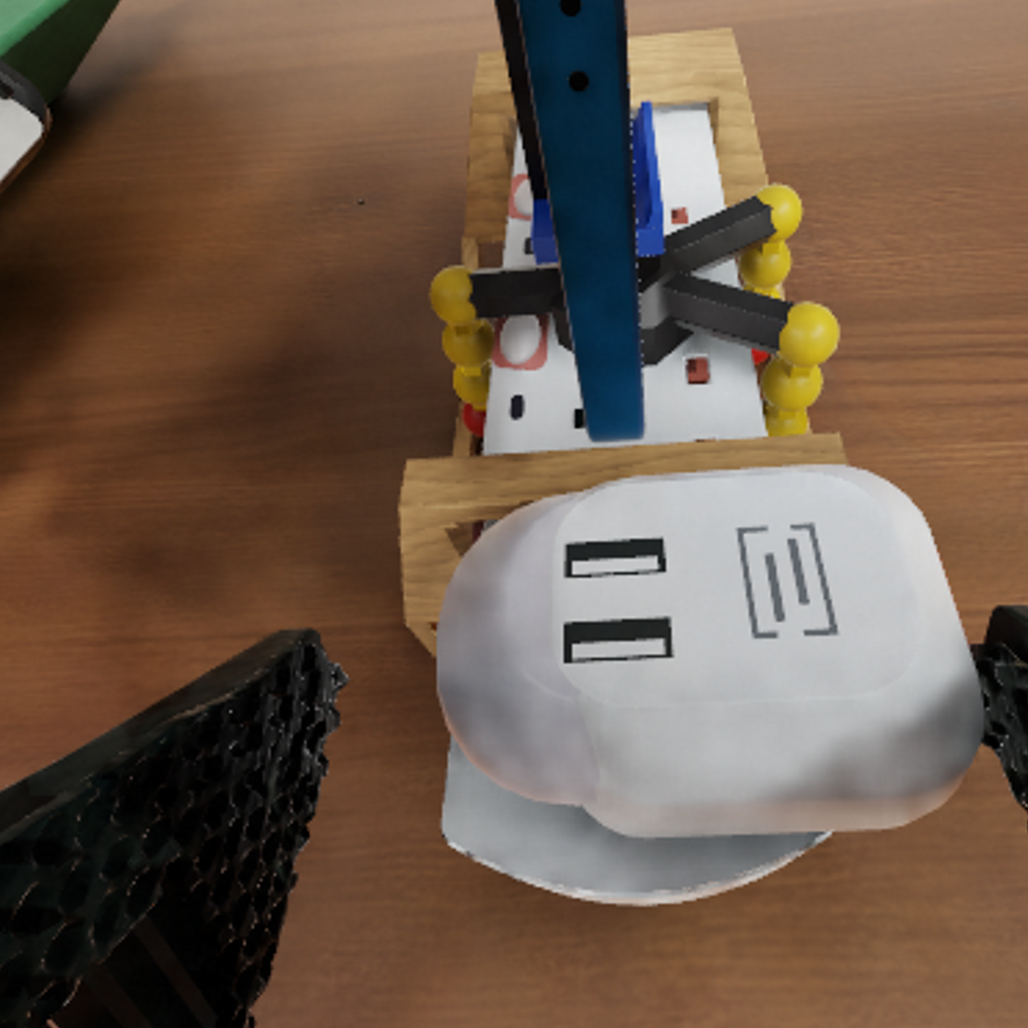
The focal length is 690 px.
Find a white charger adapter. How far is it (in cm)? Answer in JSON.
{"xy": [714, 678], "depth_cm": 7.9}
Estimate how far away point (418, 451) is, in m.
0.221
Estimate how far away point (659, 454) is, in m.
0.122
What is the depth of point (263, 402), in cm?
23.9
